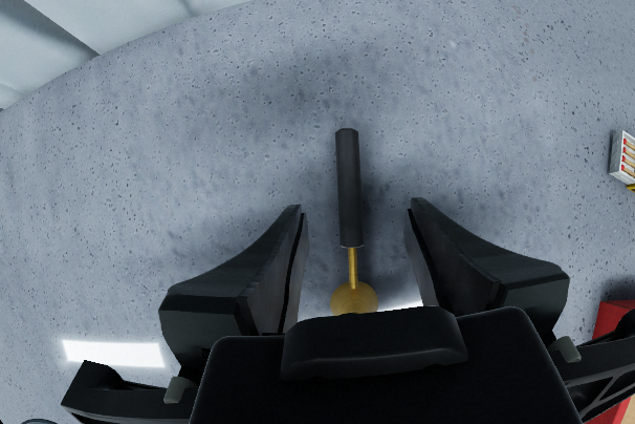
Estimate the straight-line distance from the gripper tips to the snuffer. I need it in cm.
2.3 centimeters

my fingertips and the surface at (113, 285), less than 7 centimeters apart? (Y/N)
N

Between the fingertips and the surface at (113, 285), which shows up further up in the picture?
the fingertips

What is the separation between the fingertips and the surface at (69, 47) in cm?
22.8 centimeters

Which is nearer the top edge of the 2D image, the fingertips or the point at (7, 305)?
the fingertips

